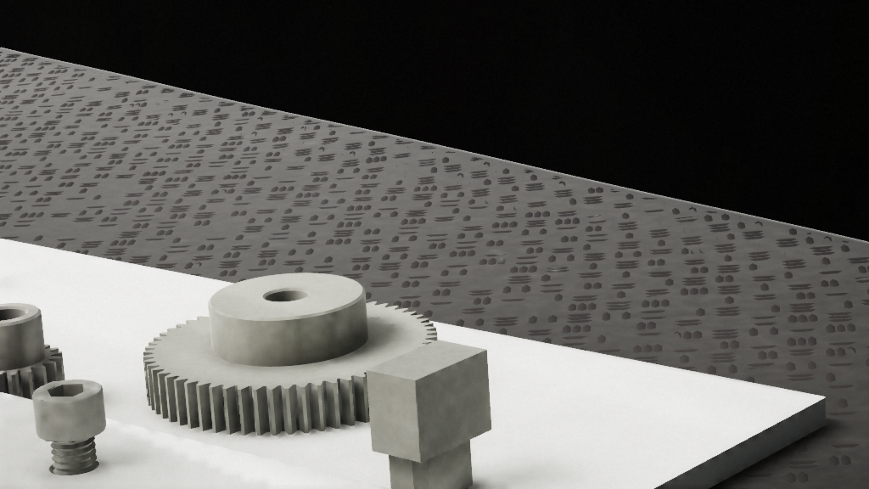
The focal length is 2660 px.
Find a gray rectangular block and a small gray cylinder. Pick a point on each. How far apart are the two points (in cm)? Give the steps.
Gray rectangular block: pixel (432, 382), depth: about 49.0 cm
Small gray cylinder: pixel (74, 416), depth: about 48.3 cm
Offset in the image plane: about 6.5 cm
Depth offset = 49.0 - 48.3 = 0.7 cm
Straight-line distance = sqrt(offset in the image plane^2 + depth offset^2) = sqrt(6.5^2 + 0.7^2) = 6.5 cm
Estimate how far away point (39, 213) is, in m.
0.755
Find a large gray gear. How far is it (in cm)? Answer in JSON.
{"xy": [294, 329], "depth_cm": 55.1}
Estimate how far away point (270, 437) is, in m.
0.540
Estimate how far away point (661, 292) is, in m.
0.640
